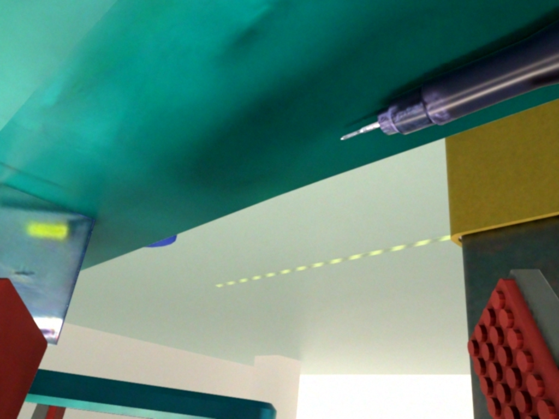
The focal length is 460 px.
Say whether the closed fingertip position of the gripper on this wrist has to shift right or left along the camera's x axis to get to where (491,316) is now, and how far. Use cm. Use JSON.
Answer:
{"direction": "right", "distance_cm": 4.2}

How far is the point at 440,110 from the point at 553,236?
0.211 m

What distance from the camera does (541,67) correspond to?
267 millimetres

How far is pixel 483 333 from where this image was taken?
0.278 ft

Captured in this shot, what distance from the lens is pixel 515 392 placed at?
0.075 meters

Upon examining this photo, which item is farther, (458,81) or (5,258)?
(5,258)

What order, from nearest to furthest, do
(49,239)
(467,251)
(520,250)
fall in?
1. (520,250)
2. (467,251)
3. (49,239)

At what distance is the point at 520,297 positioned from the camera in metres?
0.076

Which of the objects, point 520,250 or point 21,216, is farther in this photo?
point 21,216

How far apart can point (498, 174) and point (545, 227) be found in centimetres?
7.5

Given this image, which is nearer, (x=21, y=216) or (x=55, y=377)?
(x=55, y=377)

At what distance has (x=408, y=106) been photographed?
0.325 metres

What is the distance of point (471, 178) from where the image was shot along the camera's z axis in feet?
1.661

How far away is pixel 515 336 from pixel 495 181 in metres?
0.456

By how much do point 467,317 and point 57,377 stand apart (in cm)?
42.6

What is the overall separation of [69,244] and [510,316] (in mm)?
619

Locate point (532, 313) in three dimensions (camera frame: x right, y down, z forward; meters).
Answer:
(0.040, 0.017, 0.073)

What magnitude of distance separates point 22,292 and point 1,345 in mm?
550

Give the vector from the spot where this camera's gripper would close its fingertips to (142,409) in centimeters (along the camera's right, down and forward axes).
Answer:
(-3.4, 4.6, 3.3)

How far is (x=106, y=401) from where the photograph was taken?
0.417 ft

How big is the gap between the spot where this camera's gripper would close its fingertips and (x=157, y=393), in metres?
0.063

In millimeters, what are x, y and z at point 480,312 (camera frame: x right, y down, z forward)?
(198, 101, 453)

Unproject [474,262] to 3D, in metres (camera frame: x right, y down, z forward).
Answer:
(0.202, 0.055, 0.477)

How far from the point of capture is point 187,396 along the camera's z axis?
0.134m

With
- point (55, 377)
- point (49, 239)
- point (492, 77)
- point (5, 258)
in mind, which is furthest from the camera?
point (49, 239)

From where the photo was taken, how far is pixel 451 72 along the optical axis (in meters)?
0.307

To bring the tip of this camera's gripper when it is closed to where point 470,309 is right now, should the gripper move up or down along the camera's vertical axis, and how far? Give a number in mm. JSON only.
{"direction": "down", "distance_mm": 89}
